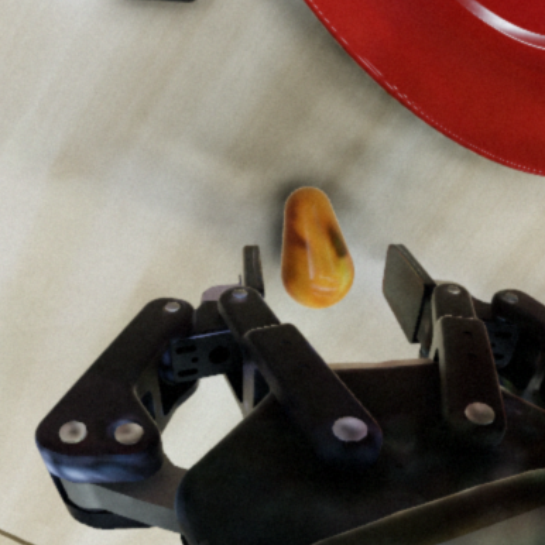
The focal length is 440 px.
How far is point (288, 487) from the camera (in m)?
0.061
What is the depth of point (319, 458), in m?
0.064
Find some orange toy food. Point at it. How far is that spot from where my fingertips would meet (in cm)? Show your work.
Where the fingertips would meet: at (323, 264), depth ≈ 16.7 cm
Orange toy food: at (312, 246), depth ≈ 15.4 cm
Ahead = object depth − fingertip depth = 15.4 − 16.7 = -1.3 cm
Right of the fingertips ≈ -0.6 cm
Down from the fingertips ≈ -0.8 cm
Straight-line distance = √(ahead² + right² + down²) = √((-1.3)² + (-0.6)² + (-0.8)²) = 1.6 cm
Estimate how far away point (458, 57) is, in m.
0.137
